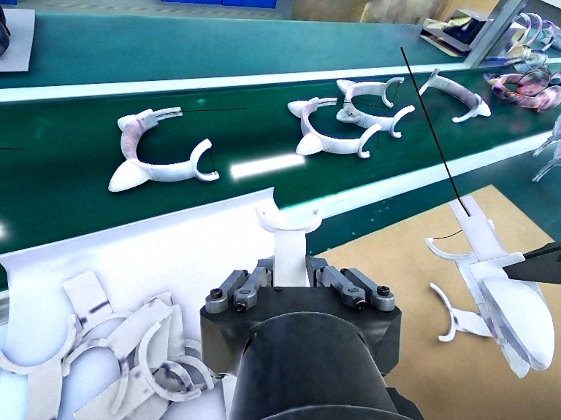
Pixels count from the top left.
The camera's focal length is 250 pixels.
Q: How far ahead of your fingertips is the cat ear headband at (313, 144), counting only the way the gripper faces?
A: 245 millimeters
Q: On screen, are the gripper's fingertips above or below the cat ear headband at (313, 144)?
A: below
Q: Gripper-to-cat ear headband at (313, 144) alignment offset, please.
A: right by 53 millimeters / up by 138 millimeters
